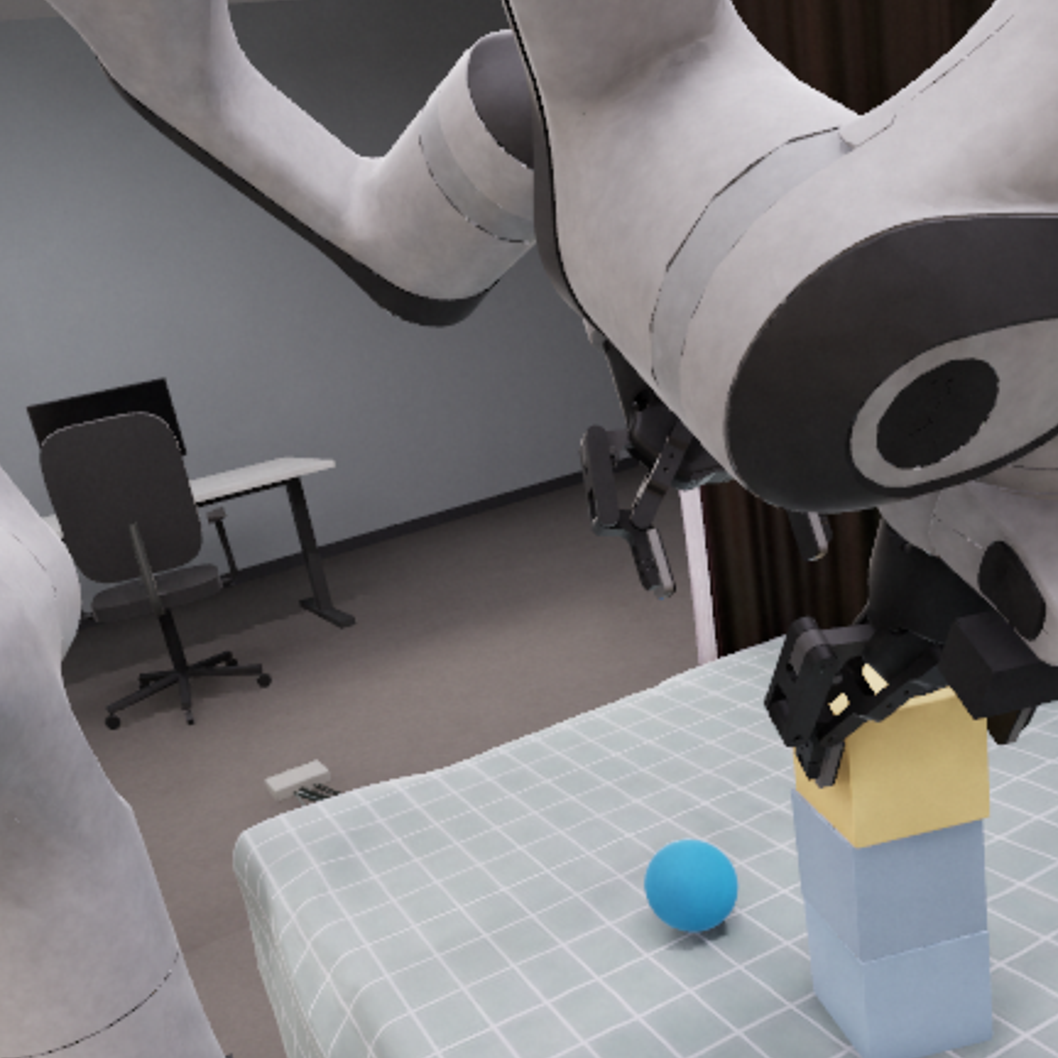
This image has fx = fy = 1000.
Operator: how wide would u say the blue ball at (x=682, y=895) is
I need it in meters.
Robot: Looks like 0.060 m.
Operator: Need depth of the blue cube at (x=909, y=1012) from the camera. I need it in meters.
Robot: Depth: 0.533 m.
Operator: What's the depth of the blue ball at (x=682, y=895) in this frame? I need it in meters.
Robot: About 0.657 m.
